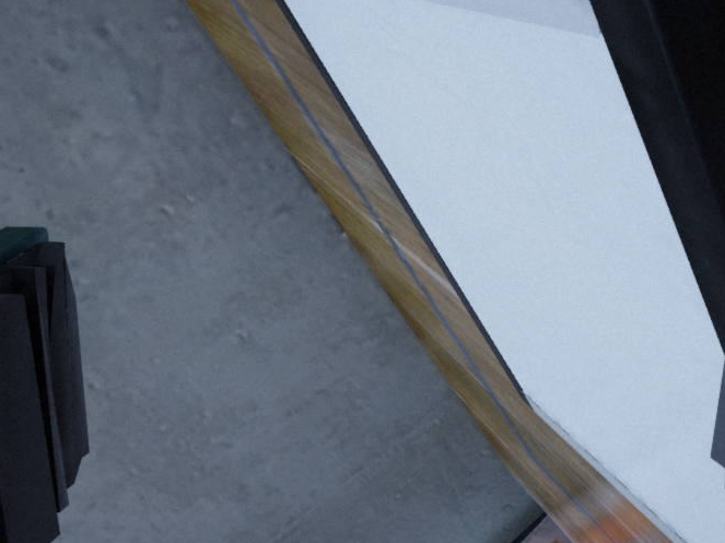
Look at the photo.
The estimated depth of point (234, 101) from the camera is 69.0 centimeters.
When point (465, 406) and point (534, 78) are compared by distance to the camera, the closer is point (534, 78).
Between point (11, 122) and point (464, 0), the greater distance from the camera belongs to point (11, 122).
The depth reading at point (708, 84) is 11.4 centimeters.
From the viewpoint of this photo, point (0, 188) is 64.9 centimeters away.
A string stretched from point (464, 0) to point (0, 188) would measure 58.3 centimeters.
